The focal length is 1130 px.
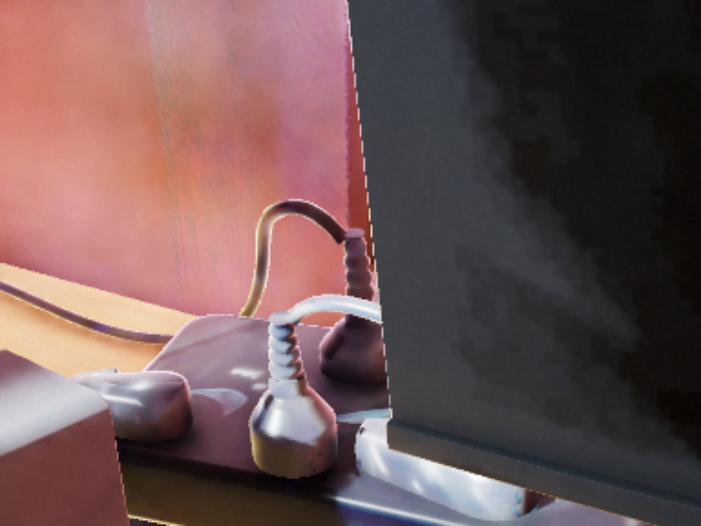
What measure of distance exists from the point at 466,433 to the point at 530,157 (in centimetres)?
8.6

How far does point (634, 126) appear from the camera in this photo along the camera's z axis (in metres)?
0.241

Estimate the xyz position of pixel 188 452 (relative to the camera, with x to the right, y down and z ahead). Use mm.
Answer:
(-63, 74, 439)

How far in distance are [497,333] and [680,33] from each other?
0.091 meters

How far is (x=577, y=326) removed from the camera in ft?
0.889

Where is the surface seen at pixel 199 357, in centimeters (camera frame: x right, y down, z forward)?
(-6.8, 4.3, 51.1)

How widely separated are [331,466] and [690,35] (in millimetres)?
245

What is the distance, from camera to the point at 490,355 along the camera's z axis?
0.948 feet

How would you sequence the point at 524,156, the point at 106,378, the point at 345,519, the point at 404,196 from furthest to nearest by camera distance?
the point at 106,378 > the point at 345,519 > the point at 404,196 > the point at 524,156

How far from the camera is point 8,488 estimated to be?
326 mm

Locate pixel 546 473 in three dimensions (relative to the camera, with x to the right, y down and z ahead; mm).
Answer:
(51, 55, 293)

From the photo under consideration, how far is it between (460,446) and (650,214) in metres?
0.090

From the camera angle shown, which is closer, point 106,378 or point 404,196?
point 404,196

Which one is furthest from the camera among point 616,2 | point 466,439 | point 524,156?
point 466,439

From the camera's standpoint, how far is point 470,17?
0.815 feet

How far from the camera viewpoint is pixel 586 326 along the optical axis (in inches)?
10.62

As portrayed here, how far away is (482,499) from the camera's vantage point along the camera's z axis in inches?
15.24

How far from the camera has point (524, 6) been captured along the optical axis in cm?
24.1

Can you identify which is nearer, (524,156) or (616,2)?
(616,2)

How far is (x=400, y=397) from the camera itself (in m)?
0.312

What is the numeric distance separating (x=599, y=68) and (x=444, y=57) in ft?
0.119

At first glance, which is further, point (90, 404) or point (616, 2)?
point (90, 404)

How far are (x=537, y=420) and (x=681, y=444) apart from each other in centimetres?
3.7
